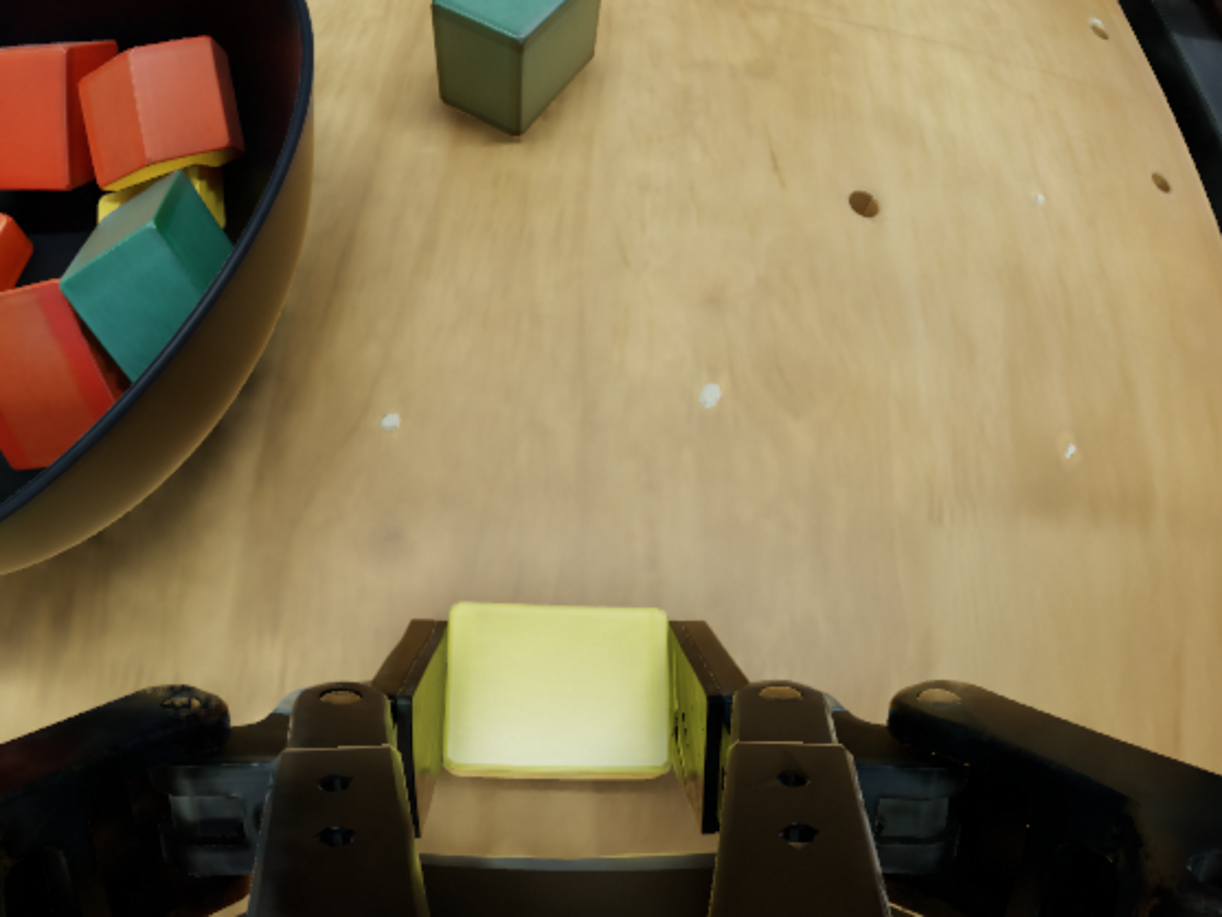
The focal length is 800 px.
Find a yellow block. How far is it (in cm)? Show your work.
Pixel: (518, 709)
Edge pixels: (445, 688), (668, 696)
Apparent span = √((668 - 445)² + (696 - 688)²) = 223 px
True span ≈ 3.6 cm
Distance = focal length · true span / apparent span = 800 · 3.6 / 223 = 12.9 cm
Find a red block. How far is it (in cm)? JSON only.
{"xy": [123, 97], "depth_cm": 15.0}
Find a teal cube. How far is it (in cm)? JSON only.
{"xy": [532, 18], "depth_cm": 17.2}
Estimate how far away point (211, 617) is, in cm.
15.8
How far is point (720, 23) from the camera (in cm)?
22.5
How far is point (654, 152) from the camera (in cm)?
20.4
